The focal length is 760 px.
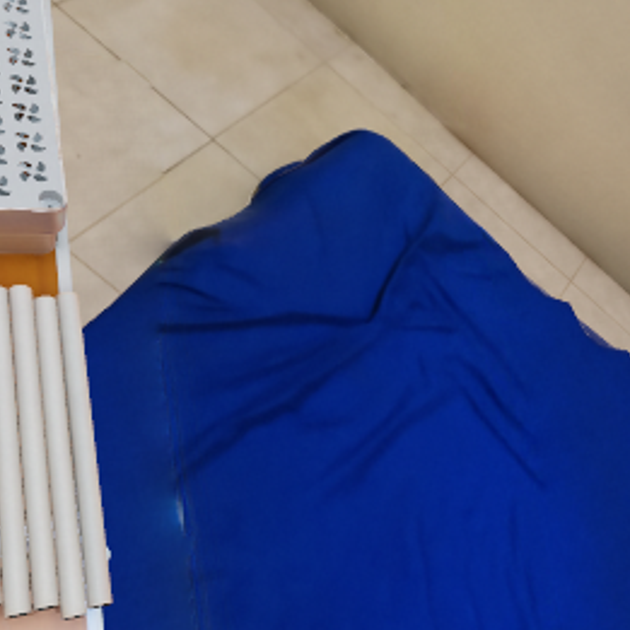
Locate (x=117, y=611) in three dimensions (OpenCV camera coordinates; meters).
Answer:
(-0.225, 0.360, 0.992)

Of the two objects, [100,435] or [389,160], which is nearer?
[100,435]

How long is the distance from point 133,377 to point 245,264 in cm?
24.8

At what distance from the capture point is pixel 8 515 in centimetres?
59.4

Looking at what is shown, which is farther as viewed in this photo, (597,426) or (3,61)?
(597,426)

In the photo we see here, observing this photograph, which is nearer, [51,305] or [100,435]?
[51,305]

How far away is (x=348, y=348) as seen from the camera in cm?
123.5

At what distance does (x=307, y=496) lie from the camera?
3.684 feet

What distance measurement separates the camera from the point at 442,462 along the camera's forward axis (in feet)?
3.93

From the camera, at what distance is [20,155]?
664 mm

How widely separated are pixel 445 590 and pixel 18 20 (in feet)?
2.90

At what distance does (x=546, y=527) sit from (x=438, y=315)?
409 millimetres

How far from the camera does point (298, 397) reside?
1.18 m

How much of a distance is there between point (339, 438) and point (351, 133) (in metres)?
0.61

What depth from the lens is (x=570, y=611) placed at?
3.729 ft

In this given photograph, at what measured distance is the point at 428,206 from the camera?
139.3cm

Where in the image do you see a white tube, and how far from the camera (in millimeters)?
(37,517), 598 millimeters

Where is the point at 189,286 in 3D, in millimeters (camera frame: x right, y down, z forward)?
(-172, -43, 1217)
